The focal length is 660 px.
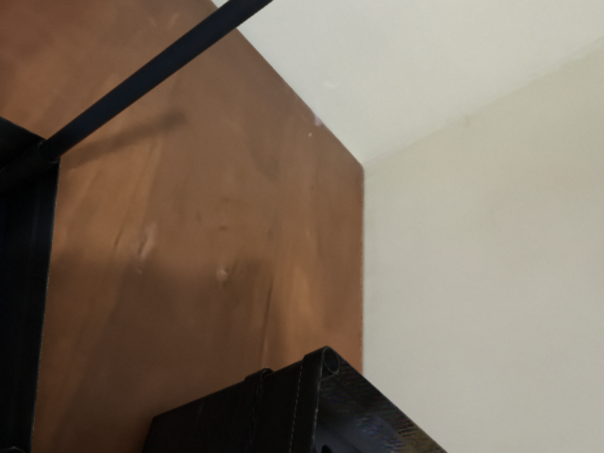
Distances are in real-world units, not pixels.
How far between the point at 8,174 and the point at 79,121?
66 mm

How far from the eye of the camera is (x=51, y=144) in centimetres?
38.3

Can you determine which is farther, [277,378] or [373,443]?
[373,443]

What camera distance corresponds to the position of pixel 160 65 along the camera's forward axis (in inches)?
13.30

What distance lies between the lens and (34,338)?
0.340 metres

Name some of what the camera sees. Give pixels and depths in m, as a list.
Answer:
- black rod (86, 119): 0.367 m

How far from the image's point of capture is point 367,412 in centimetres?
40.2

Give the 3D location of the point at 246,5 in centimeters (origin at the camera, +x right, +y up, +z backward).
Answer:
(-2.6, 10.5, -31.0)

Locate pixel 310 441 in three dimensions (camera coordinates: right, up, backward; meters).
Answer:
(0.004, -0.105, -0.320)

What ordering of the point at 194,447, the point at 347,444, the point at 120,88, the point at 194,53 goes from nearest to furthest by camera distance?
the point at 194,53 < the point at 120,88 < the point at 194,447 < the point at 347,444

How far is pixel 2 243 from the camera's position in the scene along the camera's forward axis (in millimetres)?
396

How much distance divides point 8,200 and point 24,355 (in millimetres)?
116

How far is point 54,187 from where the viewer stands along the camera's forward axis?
38.7 centimetres

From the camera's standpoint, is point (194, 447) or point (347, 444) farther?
point (347, 444)

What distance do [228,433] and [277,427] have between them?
0.039 m

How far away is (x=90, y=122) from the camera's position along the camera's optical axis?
0.367 m

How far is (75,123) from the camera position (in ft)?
1.220

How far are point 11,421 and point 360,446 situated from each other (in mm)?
215
